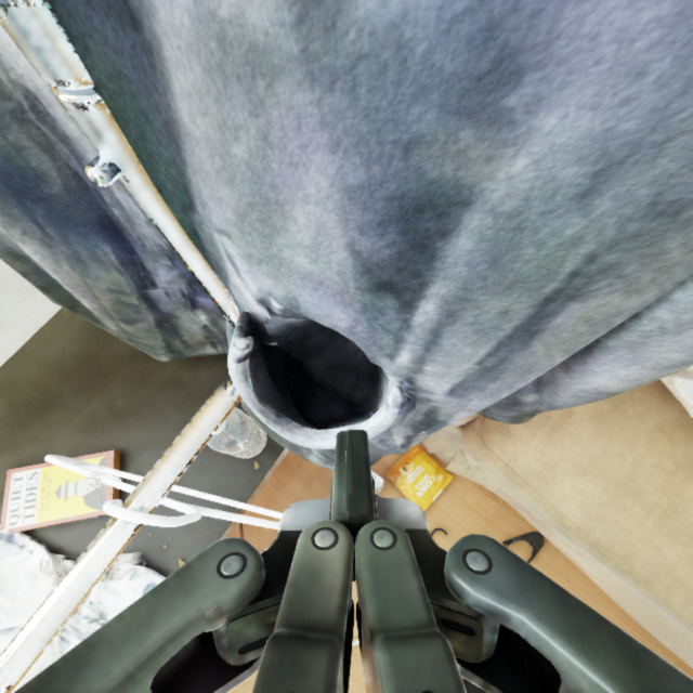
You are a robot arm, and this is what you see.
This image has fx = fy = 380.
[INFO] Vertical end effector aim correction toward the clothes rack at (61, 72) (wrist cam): up
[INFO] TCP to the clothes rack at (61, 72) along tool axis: 1.2 centimeters
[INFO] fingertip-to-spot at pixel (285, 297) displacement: 2.4 centimeters to the left; 4.6 centimeters up; 2.8 centimeters forward
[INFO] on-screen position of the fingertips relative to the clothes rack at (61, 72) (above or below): below
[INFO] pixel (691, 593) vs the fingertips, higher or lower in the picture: lower
